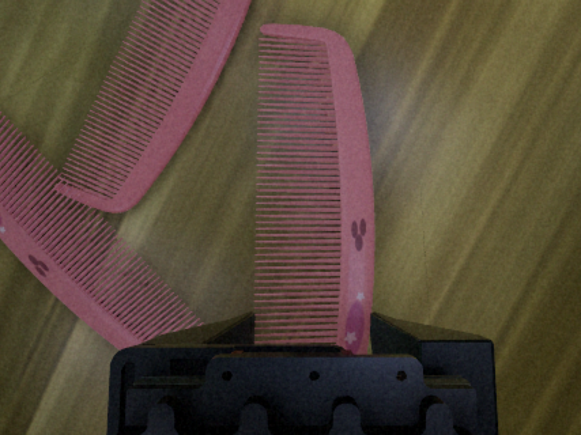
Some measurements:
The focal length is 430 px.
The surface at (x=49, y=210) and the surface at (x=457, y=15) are 9.9 in apart.
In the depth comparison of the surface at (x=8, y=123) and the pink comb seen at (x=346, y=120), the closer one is the pink comb seen at (x=346, y=120).
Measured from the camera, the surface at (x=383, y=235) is 9.7 in away.
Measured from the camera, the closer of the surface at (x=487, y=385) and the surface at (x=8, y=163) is the surface at (x=487, y=385).
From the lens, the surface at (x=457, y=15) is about 9.1 in away.
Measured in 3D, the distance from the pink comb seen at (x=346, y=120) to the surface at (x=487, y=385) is 5.1 in.
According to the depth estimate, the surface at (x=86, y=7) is 9.5 in from the camera.
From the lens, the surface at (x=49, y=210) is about 9.7 in away.
